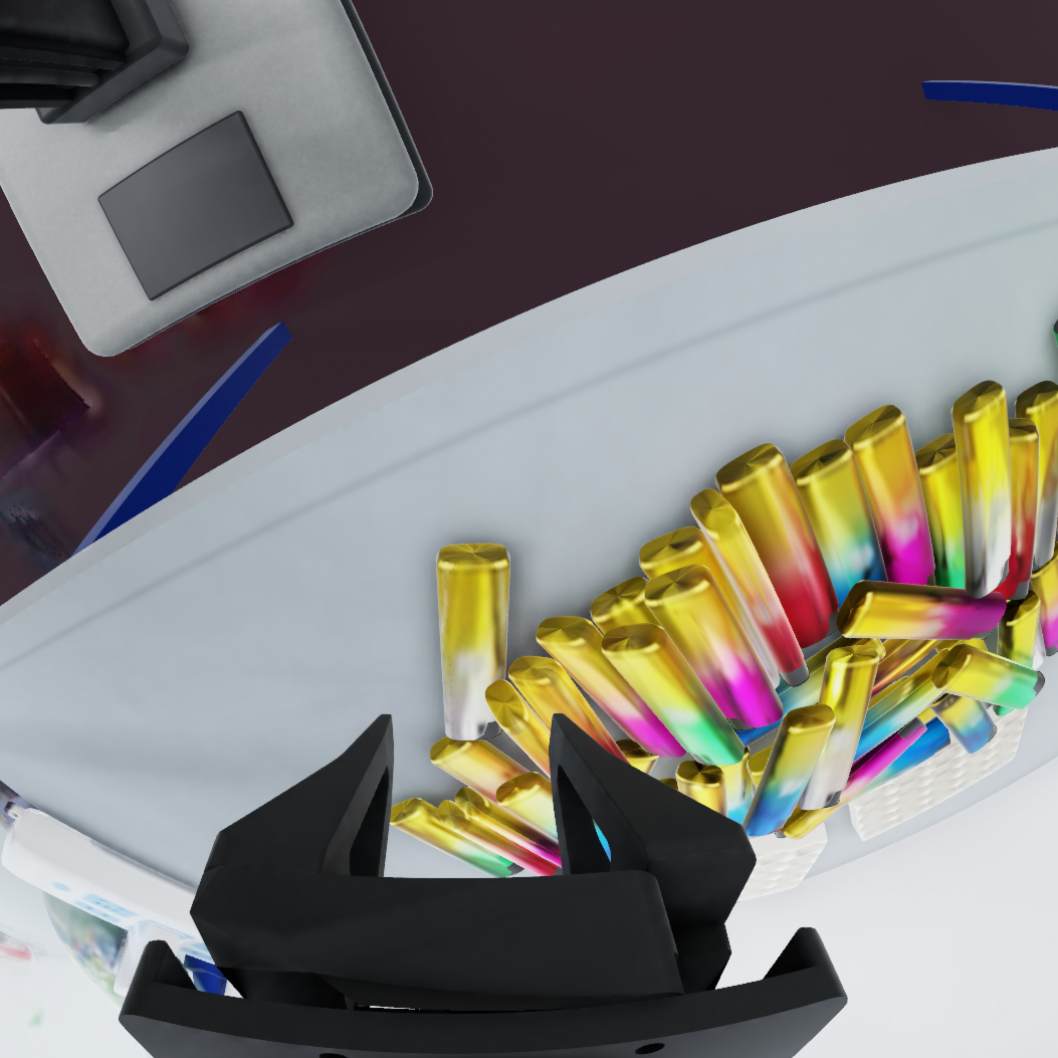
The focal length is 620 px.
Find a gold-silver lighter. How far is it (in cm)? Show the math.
Pixel: (463, 659)
Edges: (440, 642), (507, 642)
Apparent span = 507 - 440 = 67 px
True span ≈ 2.1 cm
Distance = focal length * true span / apparent span = 620 * 2.1 / 67 = 19.4 cm
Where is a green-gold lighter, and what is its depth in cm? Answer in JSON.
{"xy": [680, 684], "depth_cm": 17.7}
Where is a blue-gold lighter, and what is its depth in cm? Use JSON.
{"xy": [808, 742], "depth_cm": 19.1}
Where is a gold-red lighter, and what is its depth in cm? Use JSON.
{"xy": [777, 633], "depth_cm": 17.2}
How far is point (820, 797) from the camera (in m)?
0.21
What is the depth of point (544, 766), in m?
0.20
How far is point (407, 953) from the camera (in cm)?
7.4
